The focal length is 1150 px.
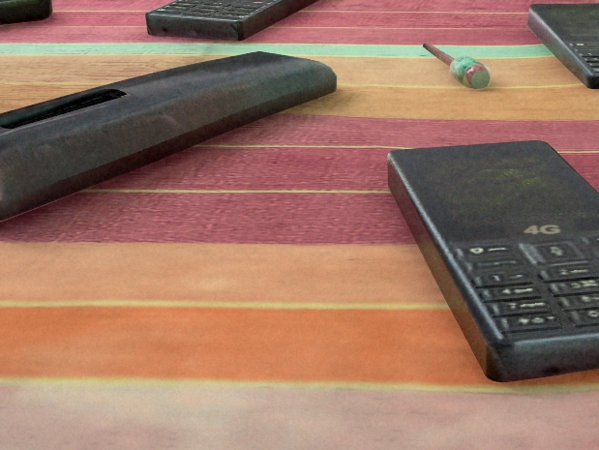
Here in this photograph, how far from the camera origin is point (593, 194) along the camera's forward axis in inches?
12.52

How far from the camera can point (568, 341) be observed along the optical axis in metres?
0.245

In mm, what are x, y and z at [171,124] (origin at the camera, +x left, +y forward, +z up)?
(44, 395, 35)

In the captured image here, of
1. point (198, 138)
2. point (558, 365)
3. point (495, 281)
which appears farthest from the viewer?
point (198, 138)

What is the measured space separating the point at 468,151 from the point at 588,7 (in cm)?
23.2

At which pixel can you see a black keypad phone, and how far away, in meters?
[485,210], 0.311 meters

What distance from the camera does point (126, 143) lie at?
379 millimetres

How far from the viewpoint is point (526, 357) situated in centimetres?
24.5

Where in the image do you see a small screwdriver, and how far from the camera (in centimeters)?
(478, 72), 46.4 centimeters

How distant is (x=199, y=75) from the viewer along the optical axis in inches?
16.77

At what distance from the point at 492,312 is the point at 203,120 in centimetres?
17.7

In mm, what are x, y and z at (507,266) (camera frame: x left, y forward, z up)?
(-51, 279, -10)

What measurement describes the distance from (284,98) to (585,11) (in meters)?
0.183

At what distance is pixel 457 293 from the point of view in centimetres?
27.1

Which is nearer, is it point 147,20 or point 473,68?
point 473,68

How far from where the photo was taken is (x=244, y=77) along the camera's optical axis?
0.431 metres

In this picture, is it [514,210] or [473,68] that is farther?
[473,68]

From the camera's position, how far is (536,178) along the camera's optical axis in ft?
1.085

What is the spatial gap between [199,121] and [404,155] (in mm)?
87
